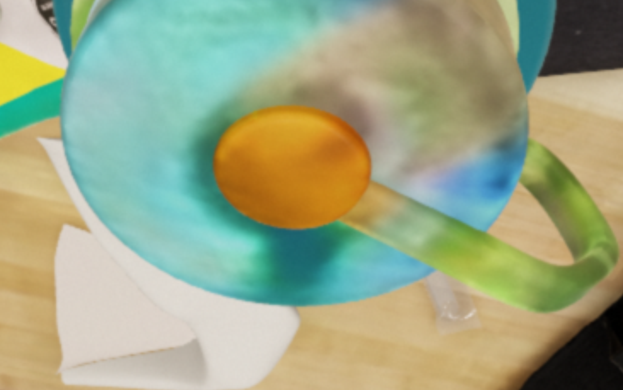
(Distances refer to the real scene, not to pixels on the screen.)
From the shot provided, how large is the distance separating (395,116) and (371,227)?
1.9 cm

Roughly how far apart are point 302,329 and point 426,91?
14.97 inches

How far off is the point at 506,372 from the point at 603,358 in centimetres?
5.9

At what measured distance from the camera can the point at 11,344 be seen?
0.491 m

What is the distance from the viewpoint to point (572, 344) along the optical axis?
0.462 m

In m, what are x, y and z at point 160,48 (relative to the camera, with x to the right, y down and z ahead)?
(-0.019, -0.019, 0.104)

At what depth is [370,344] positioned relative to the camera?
0.484 metres

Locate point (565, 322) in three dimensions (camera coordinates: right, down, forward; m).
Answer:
(0.147, 0.073, 0.466)

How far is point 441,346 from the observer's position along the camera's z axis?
0.484m

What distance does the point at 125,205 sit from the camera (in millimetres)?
124

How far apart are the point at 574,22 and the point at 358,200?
0.764 ft

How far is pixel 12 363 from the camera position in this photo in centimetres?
50.4

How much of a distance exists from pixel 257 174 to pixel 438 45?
0.031 m

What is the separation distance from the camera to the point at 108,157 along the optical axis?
117 millimetres

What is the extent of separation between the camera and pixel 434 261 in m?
0.126

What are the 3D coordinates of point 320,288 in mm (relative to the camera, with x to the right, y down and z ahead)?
(2, 15, 136)

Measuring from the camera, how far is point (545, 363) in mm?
475
